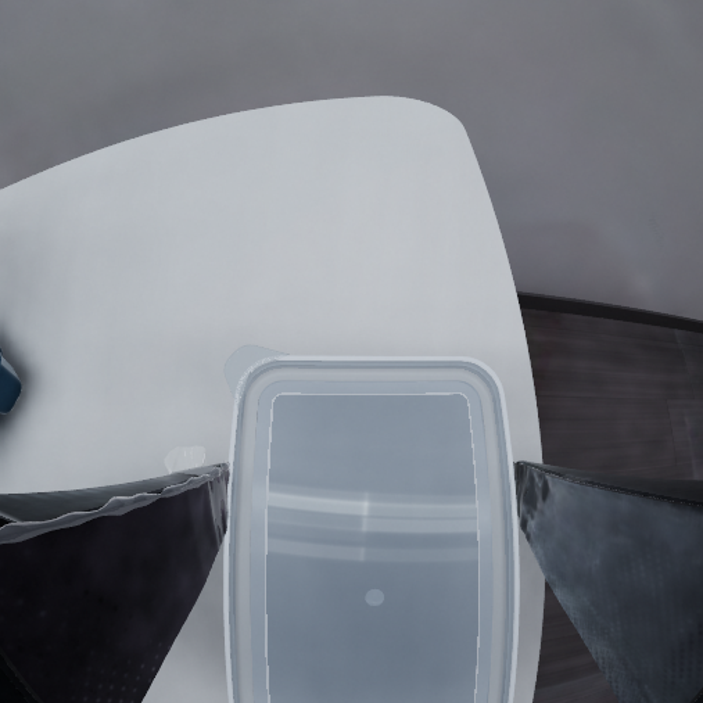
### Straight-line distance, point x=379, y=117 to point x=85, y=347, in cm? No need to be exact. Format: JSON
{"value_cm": 21}

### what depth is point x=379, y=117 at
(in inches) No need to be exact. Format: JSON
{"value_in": 8}

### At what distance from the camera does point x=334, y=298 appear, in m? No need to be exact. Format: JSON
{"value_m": 0.13}

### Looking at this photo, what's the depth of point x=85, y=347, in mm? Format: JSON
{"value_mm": 124}

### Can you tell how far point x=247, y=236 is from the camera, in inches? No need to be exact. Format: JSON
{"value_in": 6}

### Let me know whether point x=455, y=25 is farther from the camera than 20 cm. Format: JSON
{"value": true}

